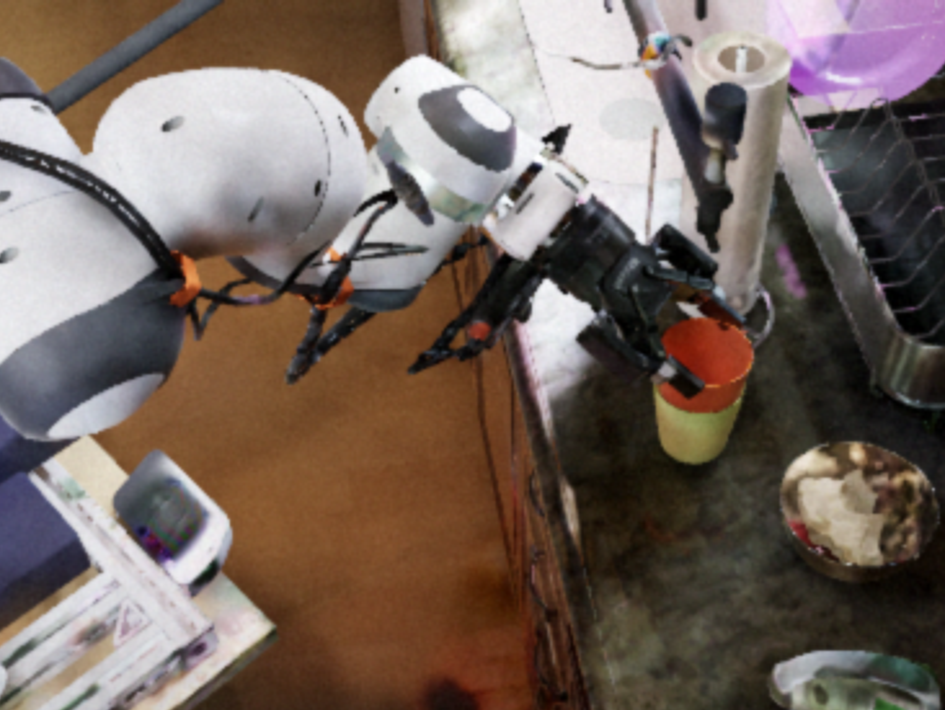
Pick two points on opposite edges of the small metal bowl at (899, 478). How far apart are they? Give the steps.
True span ≈ 11.8 cm
Opposite edges: (800, 454), (908, 562)
Apparent span = √((908 - 800)² + (562 - 454)²) = 153 px
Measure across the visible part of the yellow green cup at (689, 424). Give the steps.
True span ≈ 6.2 cm
Opposite edges: (658, 425), (732, 423)
Apparent span = √((732 - 658)² + (425 - 423)²) = 74 px
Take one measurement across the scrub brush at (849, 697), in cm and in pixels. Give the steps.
True span ≈ 11.6 cm
Opposite edges: (772, 697), (939, 697)
Apparent span = 939 - 772 = 167 px
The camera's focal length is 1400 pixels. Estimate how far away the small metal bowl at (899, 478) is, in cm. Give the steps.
Depth = focal length × true span / apparent span = 1400 × 11.8 / 153 = 108.0 cm
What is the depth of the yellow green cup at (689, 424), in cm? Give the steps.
Depth = focal length × true span / apparent span = 1400 × 6.2 / 74 = 117.3 cm
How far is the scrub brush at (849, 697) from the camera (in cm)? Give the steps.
Depth = focal length × true span / apparent span = 1400 × 11.6 / 167 = 97.2 cm
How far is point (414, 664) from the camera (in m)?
2.145
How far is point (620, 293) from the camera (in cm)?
112.2
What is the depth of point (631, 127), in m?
1.848
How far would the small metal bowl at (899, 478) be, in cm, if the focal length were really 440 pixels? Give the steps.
Depth = focal length × true span / apparent span = 440 × 11.8 / 153 = 33.9 cm
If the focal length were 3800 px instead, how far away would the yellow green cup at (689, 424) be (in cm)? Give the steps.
Depth = focal length × true span / apparent span = 3800 × 6.2 / 74 = 318.4 cm
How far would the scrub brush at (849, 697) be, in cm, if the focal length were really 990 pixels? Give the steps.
Depth = focal length × true span / apparent span = 990 × 11.6 / 167 = 68.8 cm
